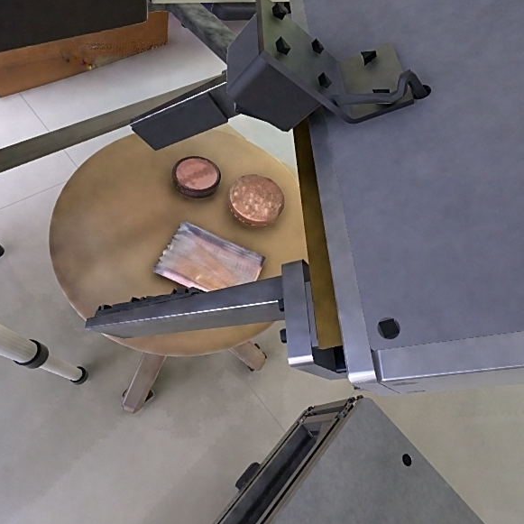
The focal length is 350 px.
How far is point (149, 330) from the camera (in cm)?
13.0
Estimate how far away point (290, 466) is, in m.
0.407
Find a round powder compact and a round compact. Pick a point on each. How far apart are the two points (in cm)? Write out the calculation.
Round powder compact: pixel (194, 169), depth ≈ 43.9 cm
Round compact: pixel (251, 205), depth ≈ 42.7 cm
Offset in the image plane ≈ 8.5 cm
Depth offset = 43.9 - 42.7 = 1.2 cm
Distance = sqrt(offset in the image plane^2 + depth offset^2) = sqrt(8.5^2 + 1.2^2) = 8.6 cm
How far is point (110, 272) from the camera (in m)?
0.361
